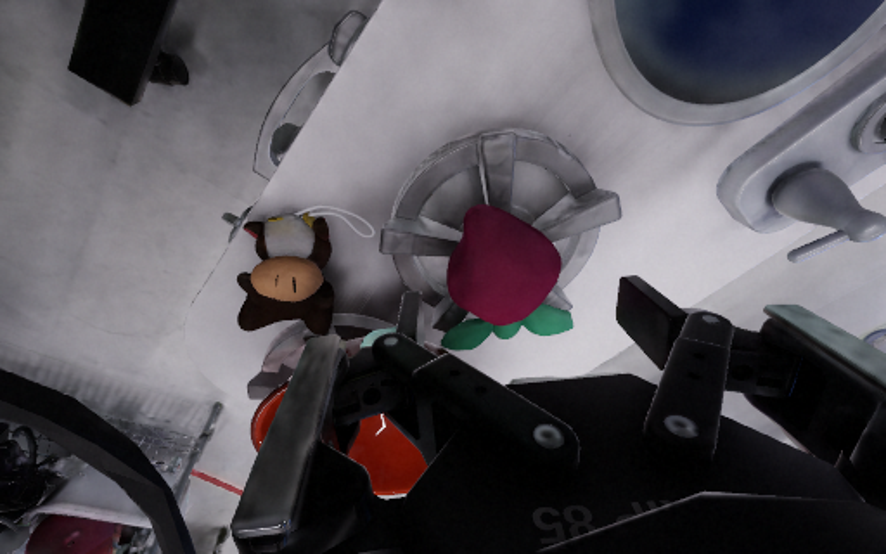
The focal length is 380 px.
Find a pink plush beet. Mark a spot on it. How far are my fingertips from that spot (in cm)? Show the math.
Where the fingertips would meet: at (514, 292), depth ≈ 17.3 cm
Pink plush beet: at (500, 281), depth ≈ 18.6 cm
Ahead = object depth - fingertip depth = 18.6 - 17.3 = 1.3 cm
Right of the fingertips ≈ -0.4 cm
Down from the fingertips ≈ -0.5 cm
Straight-line distance = √(ahead² + right² + down²) = √(1.3² + (-0.4)² + (-0.5)²) = 1.4 cm
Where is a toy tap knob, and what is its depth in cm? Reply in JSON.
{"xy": [826, 206], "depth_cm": 19.5}
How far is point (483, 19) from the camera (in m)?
0.172
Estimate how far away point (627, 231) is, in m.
0.251
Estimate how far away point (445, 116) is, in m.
0.196
